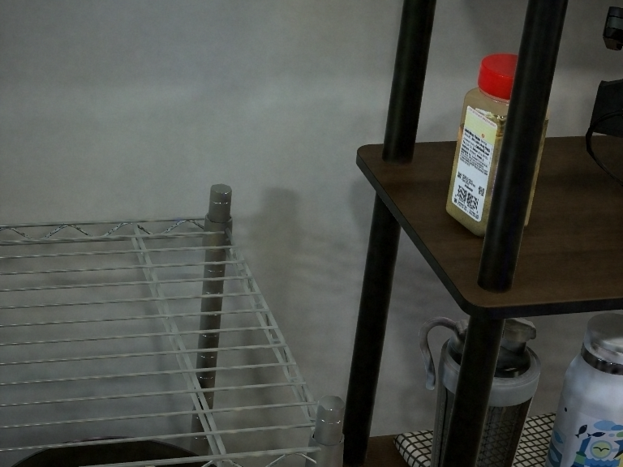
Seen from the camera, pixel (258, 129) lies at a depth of 1.6 meters.
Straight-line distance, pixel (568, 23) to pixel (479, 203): 0.4 meters.
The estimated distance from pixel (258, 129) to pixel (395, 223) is 0.2 meters.
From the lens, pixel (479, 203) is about 1.3 meters away.
